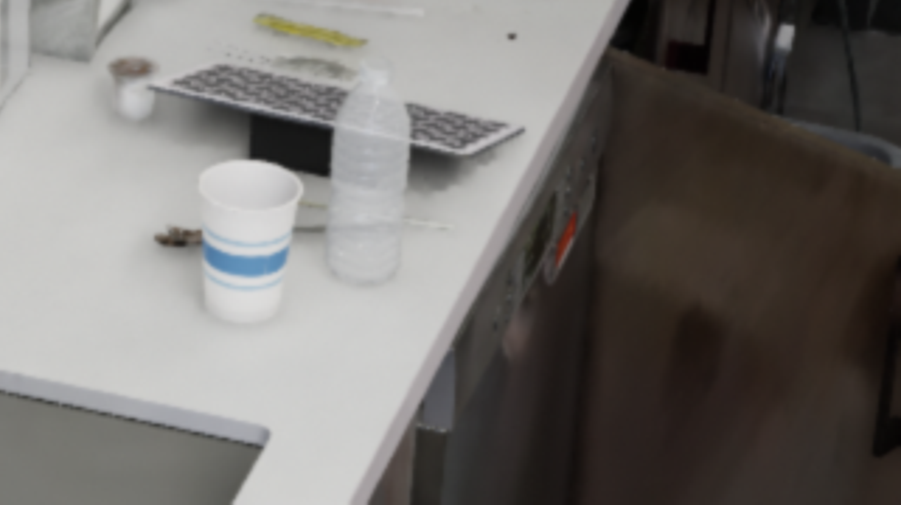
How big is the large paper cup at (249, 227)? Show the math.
True size ≈ 13.7 cm
Edge pixels: (249, 160), (249, 322)
Size in the image = 322 − 160 = 162 px
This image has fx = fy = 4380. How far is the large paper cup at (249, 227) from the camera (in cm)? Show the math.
Depth = focal length × true size ÷ size in the image = 4380 × 13.7 ÷ 162 = 370.4 cm
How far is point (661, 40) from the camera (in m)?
4.748
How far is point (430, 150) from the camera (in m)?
3.823
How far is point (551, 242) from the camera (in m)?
4.067
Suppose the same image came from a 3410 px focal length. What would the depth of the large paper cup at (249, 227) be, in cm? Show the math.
Depth = focal length × true size ÷ size in the image = 3410 × 13.7 ÷ 162 = 288.4 cm
